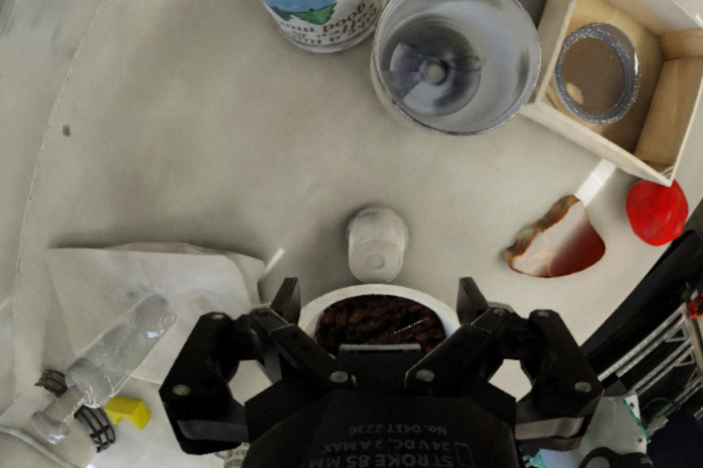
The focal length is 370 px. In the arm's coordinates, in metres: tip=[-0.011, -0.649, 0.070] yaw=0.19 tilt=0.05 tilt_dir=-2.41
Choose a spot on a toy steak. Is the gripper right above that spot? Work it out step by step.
Toy steak: at (551, 256)
Where the gripper would land: (382, 252)
Gap right in the image ≈ 0.141 m
Gap up in the image ≈ -0.020 m
Image right, in the arm's axes = (cos(yaw), sin(yaw)) = (cos(0.19), sin(0.19)) = (0.982, 0.189)
Image up, in the arm's axes = (-sin(yaw), cos(yaw)) = (-0.189, 0.982)
Move = gap right × image right + gap up × image up = 0.141 × (0.982, 0.189) + (-0.020) × (-0.189, 0.982) = (0.142, 0.007) m
New position = tip + move = (-0.011, -0.649) + (0.142, 0.007) = (0.131, -0.642) m
Length of the move = √(0.142² + 0.007²) = 0.142 m
Lined up (within 0.02 m)? 0.142 ≥ 0.02, so no
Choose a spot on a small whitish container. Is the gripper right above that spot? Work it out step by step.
Small whitish container: at (373, 234)
Where the gripper would land: (382, 252)
Gap right in the image ≈ -0.007 m
Gap up in the image ≈ 0.013 m
Image right, in the arm's axes = (cos(yaw), sin(yaw)) = (cos(0.19), sin(0.19)) = (0.982, 0.189)
Image up, in the arm's axes = (-sin(yaw), cos(yaw)) = (-0.189, 0.982)
Move = gap right × image right + gap up × image up = -0.007 × (0.982, 0.189) + 0.013 × (-0.189, 0.982) = (-0.009, 0.011) m
New position = tip + move = (-0.011, -0.649) + (-0.009, 0.011) = (-0.020, -0.638) m
Length of the move = √((-0.009)² + 0.011²) = 0.014 m
Lined up (within 0.02 m)? 0.014 < 0.02, so yes
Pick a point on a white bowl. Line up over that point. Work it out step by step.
White bowl: at (446, 314)
Where the gripper would land: (382, 252)
Gap right in the image ≈ 0.045 m
Gap up in the image ≈ -0.044 m
Image right, in the arm's axes = (cos(yaw), sin(yaw)) = (cos(0.19), sin(0.19)) = (0.982, 0.189)
Image up, in the arm's axes = (-sin(yaw), cos(yaw)) = (-0.189, 0.982)
Move = gap right × image right + gap up × image up = 0.045 × (0.982, 0.189) + (-0.044) × (-0.189, 0.982) = (0.053, -0.035) m
New position = tip + move = (-0.011, -0.649) + (0.053, -0.035) = (0.042, -0.684) m
Length of the move = √(0.053² + (-0.035)²) = 0.064 m
Lined up to begin with (within 0.02 m)? 0.064 ≥ 0.02, so no
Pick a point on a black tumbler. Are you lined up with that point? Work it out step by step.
Black tumbler: at (425, 46)
Where the gripper would land: (382, 252)
Gap right in the image ≈ 0.029 m
Gap up in the image ≈ 0.144 m
Image right, in the arm's axes = (cos(yaw), sin(yaw)) = (cos(0.19), sin(0.19)) = (0.982, 0.189)
Image up, in the arm's axes = (-sin(yaw), cos(yaw)) = (-0.189, 0.982)
Move = gap right × image right + gap up × image up = 0.029 × (0.982, 0.189) + 0.144 × (-0.189, 0.982) = (0.001, 0.147) m
New position = tip + move = (-0.011, -0.649) + (0.001, 0.147) = (-0.010, -0.502) m
Length of the move = √(0.001² + 0.147²) = 0.147 m
Lined up (within 0.02 m)? 0.147 ≥ 0.02, so no
